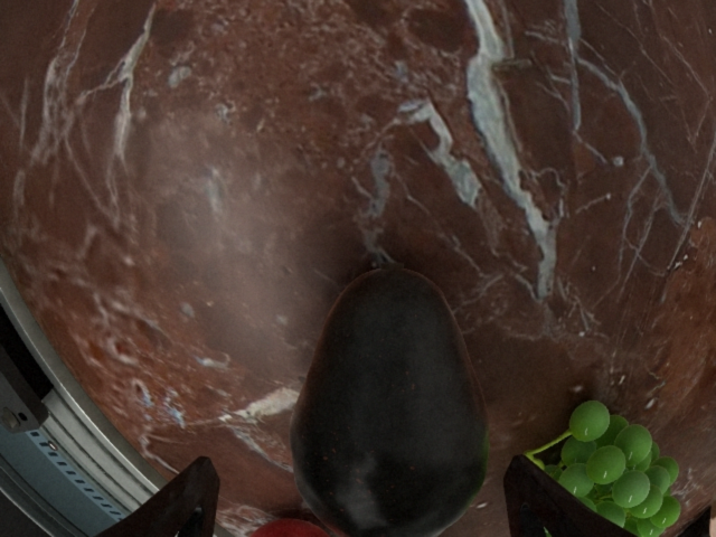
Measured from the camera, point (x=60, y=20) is 8 cm away.
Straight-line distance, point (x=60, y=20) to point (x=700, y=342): 33 cm.
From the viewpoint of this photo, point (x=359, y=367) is 8 cm away.
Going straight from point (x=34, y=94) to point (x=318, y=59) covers 12 cm.
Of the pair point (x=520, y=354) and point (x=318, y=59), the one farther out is point (x=520, y=354).
